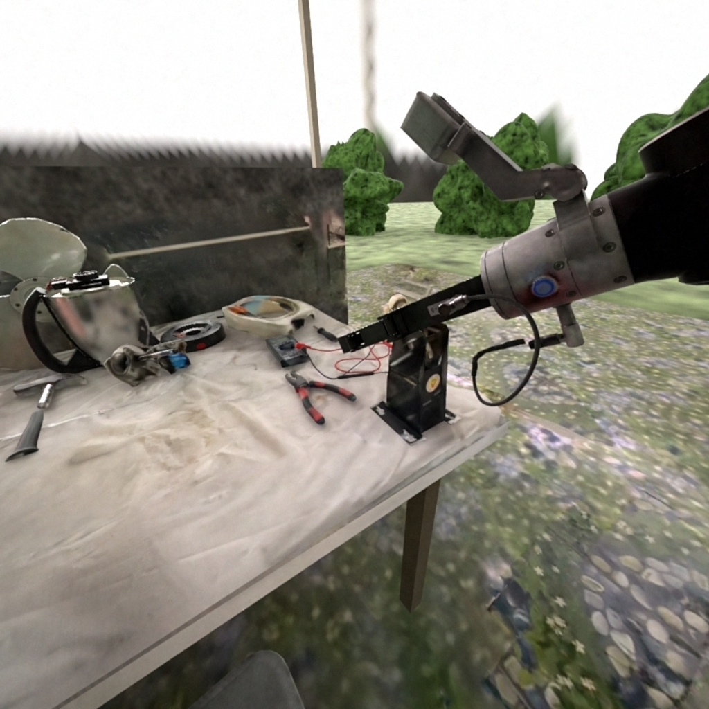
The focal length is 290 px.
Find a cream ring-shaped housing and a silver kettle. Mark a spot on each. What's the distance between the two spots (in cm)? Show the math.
Cream ring-shaped housing: pixel (244, 320), depth ≈ 76.5 cm
Silver kettle: pixel (93, 298), depth ≈ 59.1 cm
Gap in the image plane ≈ 24.6 cm
Depth gap = 76.5 - 59.1 = 17.4 cm
Total distance = √(gap in the image plane² + depth gap²) = √(24.6² + 17.4²) = 30.1 cm
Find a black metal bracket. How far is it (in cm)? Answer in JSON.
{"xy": [428, 364], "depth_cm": 47.4}
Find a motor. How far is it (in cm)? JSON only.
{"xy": [133, 363], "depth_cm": 58.9}
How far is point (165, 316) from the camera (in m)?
1.053
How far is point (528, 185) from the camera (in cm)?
18.0
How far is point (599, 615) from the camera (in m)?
0.780
